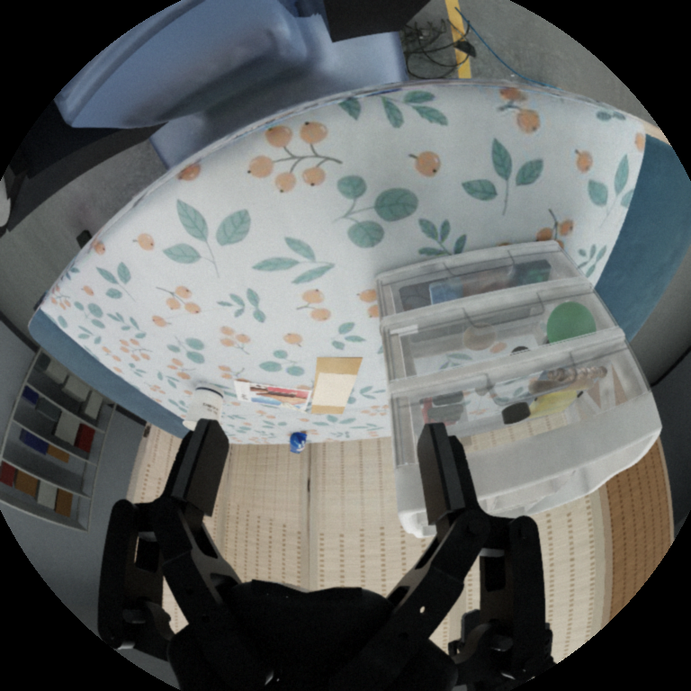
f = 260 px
> How far does the bookmark @ [341, 381] lie from the point of view of this shot?
0.427 meters
> The spot at pixel [414, 178] or the postcard @ [258, 395], farther from camera?
the postcard @ [258, 395]
> Of the spot at pixel [163, 276] and the spot at pixel [572, 172], which lies nearer to the camera?
the spot at pixel [572, 172]
> Can you tell if the spot at pixel [390, 238] is more than 0.1 meters away from the camera? Reply YES or NO.
YES
